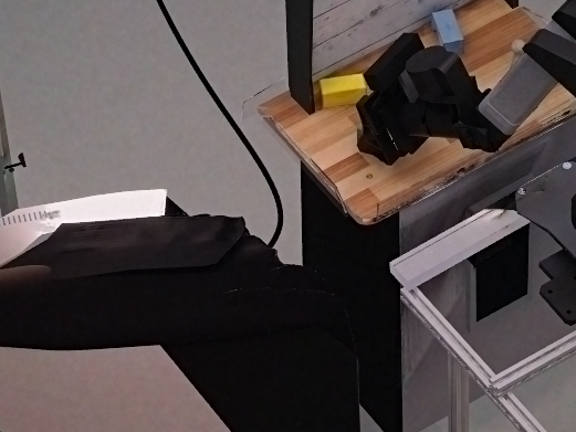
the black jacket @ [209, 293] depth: 4.3 m.
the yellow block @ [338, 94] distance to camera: 4.4 m.
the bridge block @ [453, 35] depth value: 4.5 m.
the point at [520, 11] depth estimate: 4.6 m.
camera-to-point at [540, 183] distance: 4.3 m.
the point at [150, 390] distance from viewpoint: 4.2 m.
